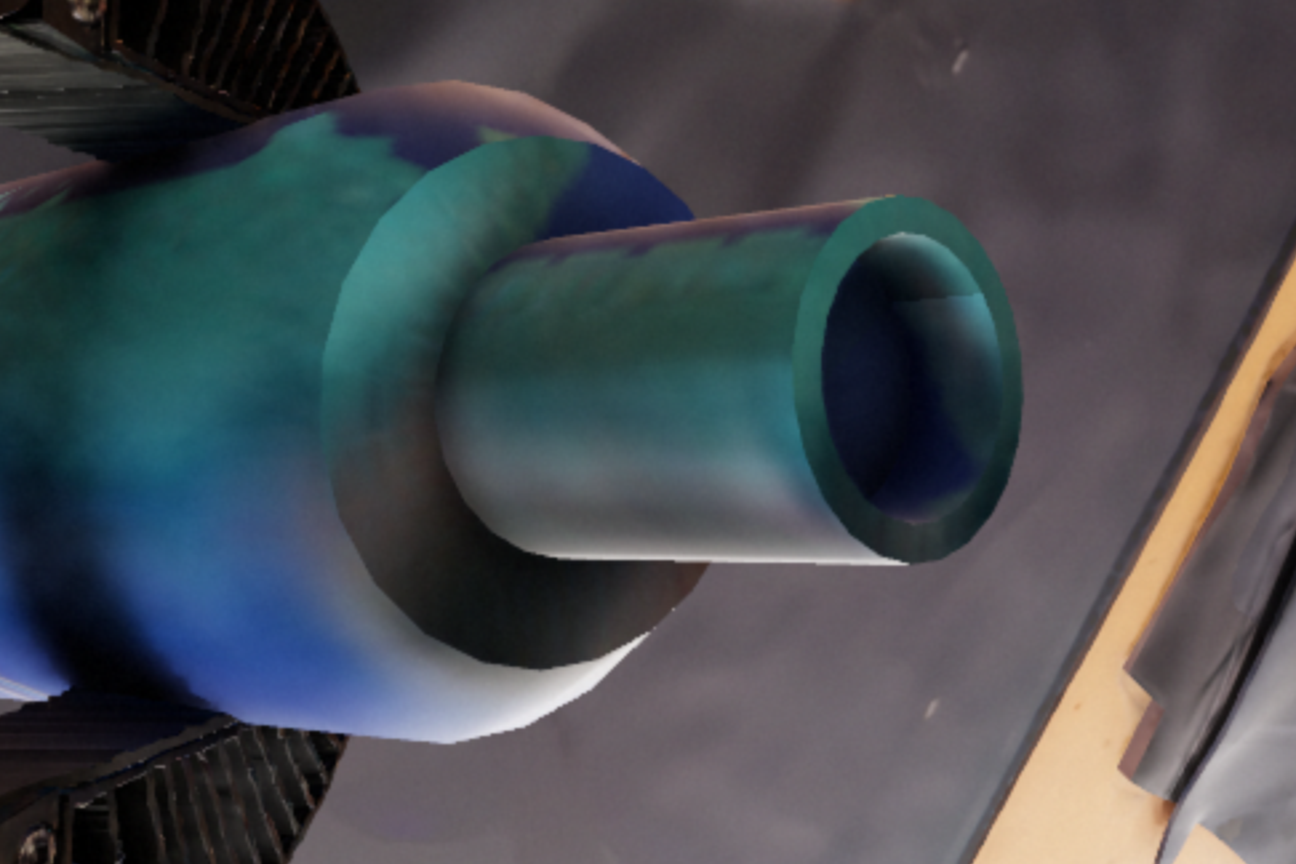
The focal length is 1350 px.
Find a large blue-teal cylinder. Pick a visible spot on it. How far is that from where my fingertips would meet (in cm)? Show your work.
Where the fingertips would meet: pixel (298, 415), depth ≈ 18.7 cm
Large blue-teal cylinder: pixel (284, 390), depth ≈ 11.8 cm
Forward = object depth - fingertip depth = 11.8 - 18.7 = -6.9 cm
Right of the fingertips ≈ 2.5 cm
Down from the fingertips ≈ -1.2 cm
Total distance = √(forward² + right² + down²) = √((-6.9)² + 2.5² + (-1.2)²) = 7.4 cm
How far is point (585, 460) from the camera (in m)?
0.111
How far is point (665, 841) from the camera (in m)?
0.486
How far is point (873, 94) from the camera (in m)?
0.409
